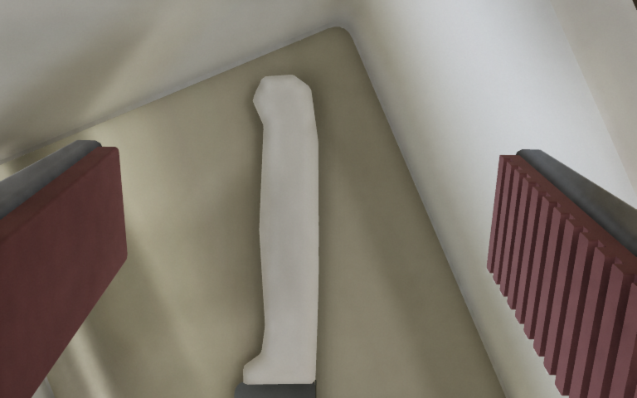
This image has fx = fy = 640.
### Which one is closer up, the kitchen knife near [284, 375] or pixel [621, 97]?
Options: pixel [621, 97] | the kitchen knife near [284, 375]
pixel [621, 97]

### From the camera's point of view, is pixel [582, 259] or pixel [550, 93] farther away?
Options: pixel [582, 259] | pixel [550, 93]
pixel [550, 93]

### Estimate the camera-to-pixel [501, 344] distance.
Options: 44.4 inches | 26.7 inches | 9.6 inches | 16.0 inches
9.6 inches

